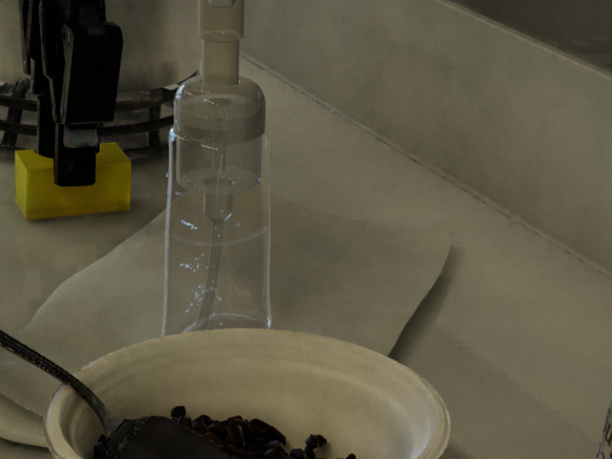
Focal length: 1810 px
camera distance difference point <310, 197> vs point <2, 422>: 29.6 centimetres
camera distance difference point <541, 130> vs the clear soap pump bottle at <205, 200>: 20.4 centimetres
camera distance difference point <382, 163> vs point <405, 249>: 16.8 centimetres
